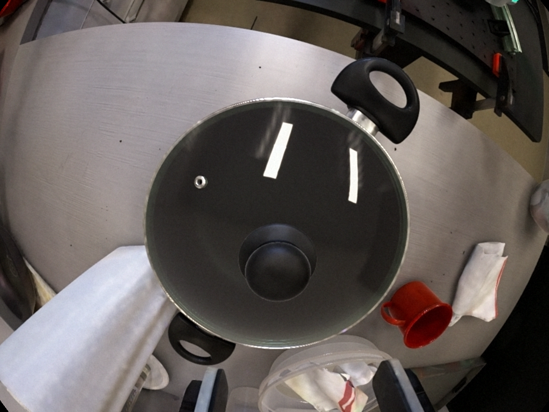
the red mug at x=420, y=315 lateral offset from jaws ... 19 centimetres right
distance camera to the striped towel at x=484, y=260 ... 29 centimetres
point x=191, y=121 lateral displacement from the fingertips ... 12 centimetres left
tool-frame move to the black pot at x=395, y=118 ... 9 centimetres right, 12 centimetres up, 12 centimetres forward
end effector centering move for point x=341, y=63 ... 7 centimetres right, 20 centimetres up
lateral move to align with the striped towel at x=484, y=260 ... 37 centimetres right
fingertip distance (point x=176, y=330) ... 20 centimetres
